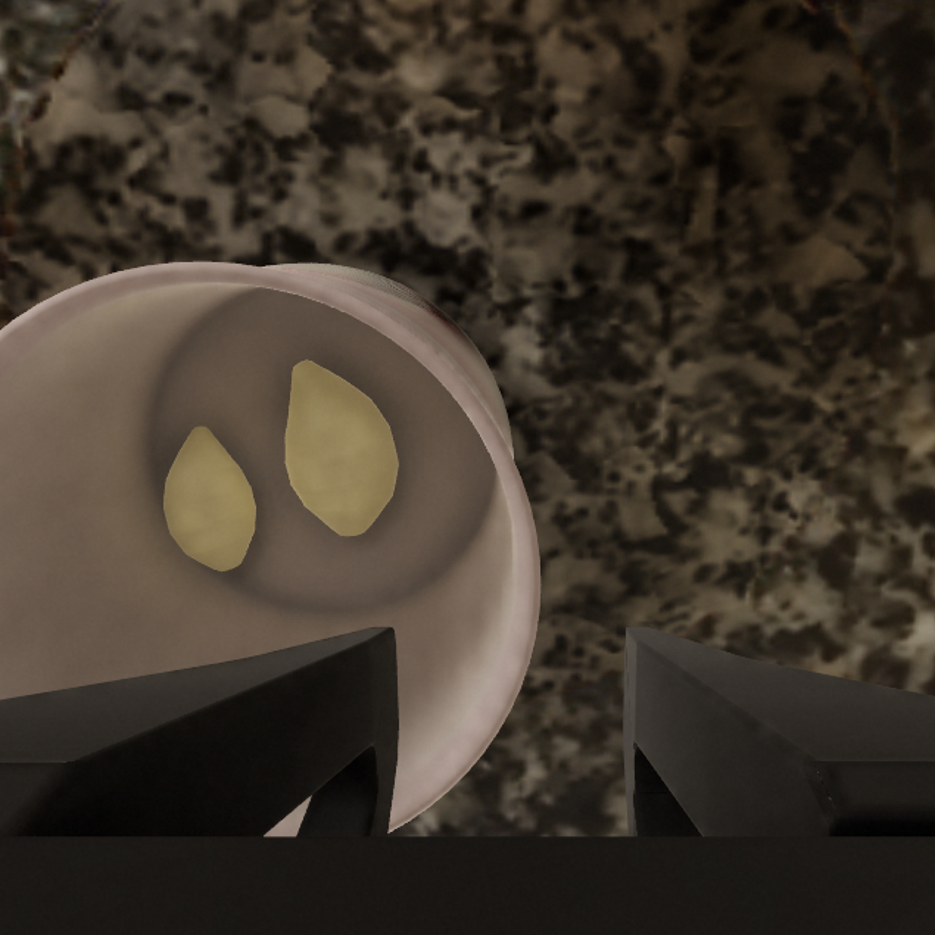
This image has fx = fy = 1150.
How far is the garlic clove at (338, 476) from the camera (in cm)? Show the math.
Actual size ≈ 3.2 cm
Edge pixels: (332, 529), (349, 383)
Size in pixels = √((349 - 332)² + (529 - 383)²) = 147 px
Depth = focal length × actual size / size in pixels = 1150 × 3.2 / 147 = 25.0 cm
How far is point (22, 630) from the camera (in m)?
0.200
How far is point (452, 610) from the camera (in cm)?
24.0
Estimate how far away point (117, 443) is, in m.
0.243
